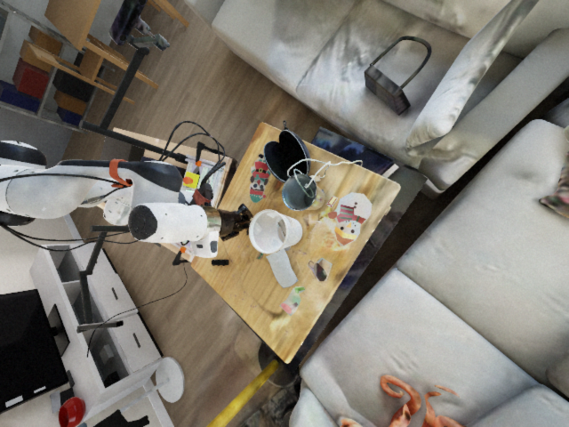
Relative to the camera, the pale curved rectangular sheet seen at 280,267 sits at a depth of 67.5 centimeters.
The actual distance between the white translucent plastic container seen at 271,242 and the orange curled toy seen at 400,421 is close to 88.1 centimeters.
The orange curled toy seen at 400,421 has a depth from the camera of 85.3 centimeters.
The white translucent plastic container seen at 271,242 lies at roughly 65.8 centimeters from the camera.
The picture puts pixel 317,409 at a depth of 108.2 centimeters.
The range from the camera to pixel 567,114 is 78.2 centimeters.
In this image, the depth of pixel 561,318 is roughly 76.9 centimeters.
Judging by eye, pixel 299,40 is 139.4 centimeters from the camera.
